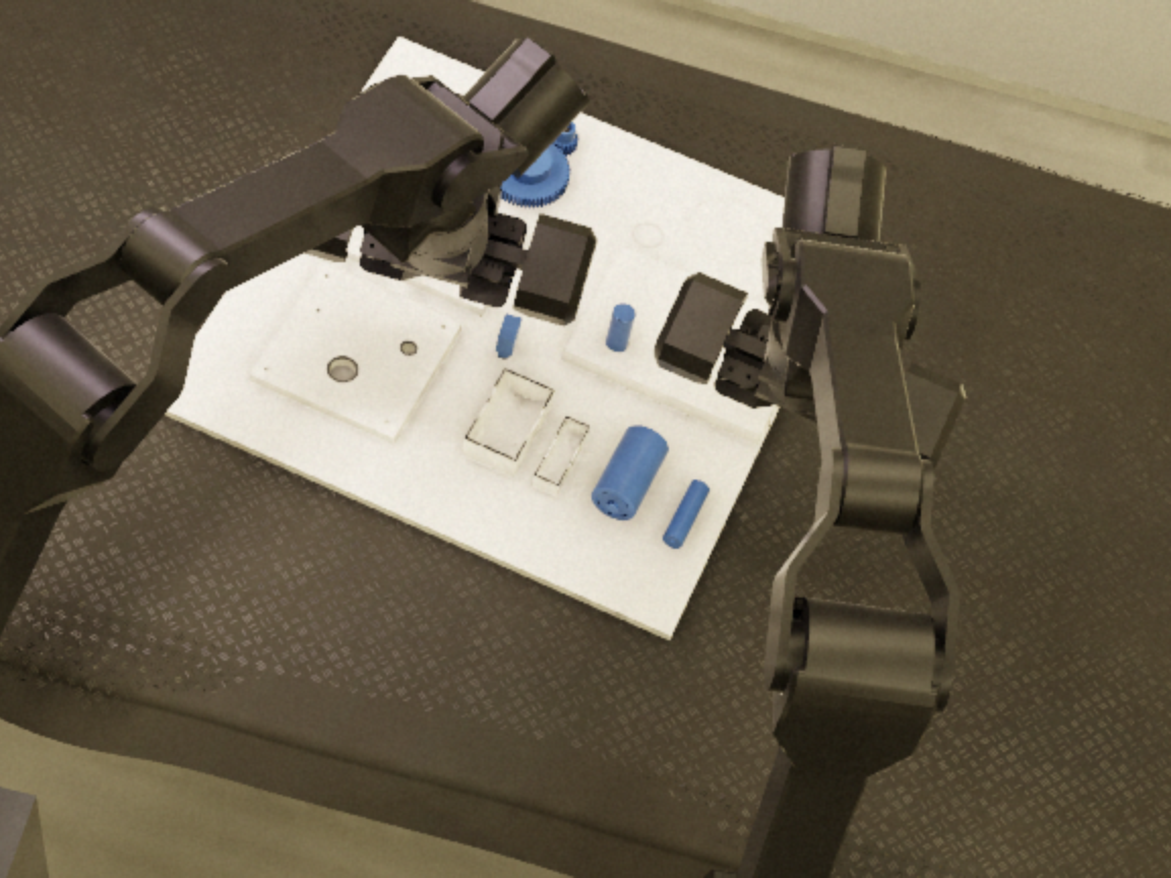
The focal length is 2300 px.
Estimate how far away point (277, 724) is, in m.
1.440
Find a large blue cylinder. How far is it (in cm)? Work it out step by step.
Position in the image: (629, 464)
Edges: (607, 516), (652, 429)
Span in the image = sqrt((652 - 607)^2 + (516 - 429)^2) = 98 px
Actual span: about 6.6 cm
Distance from the camera = focal length * actual span / span in the image = 2300 * 6.6 / 98 = 154.9 cm
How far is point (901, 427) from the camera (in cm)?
111.6
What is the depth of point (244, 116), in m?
1.701
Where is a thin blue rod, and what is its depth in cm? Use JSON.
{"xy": [675, 539], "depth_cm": 152.5}
